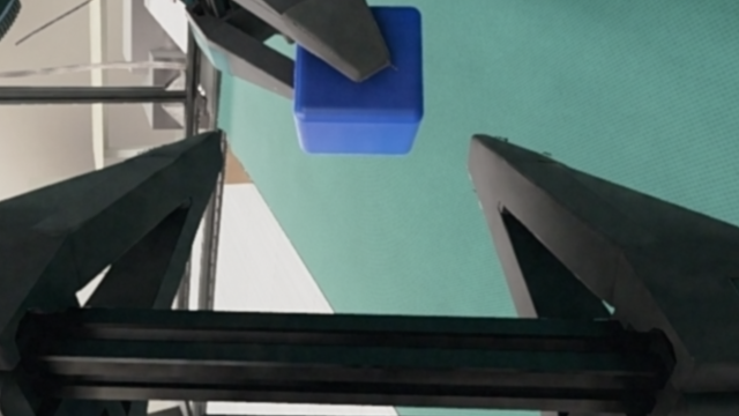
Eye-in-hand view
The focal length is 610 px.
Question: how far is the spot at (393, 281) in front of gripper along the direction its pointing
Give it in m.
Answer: roughly 0.119 metres

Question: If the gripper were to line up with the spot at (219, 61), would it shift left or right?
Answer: left

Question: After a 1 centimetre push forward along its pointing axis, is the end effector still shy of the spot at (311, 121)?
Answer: yes

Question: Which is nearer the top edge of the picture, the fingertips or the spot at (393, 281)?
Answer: the fingertips

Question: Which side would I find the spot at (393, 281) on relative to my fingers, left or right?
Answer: right

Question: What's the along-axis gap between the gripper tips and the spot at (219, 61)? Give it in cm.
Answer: roughly 9.5 centimetres

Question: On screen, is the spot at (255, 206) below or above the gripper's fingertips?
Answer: below

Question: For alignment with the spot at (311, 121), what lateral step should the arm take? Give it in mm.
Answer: 11 millimetres to the left

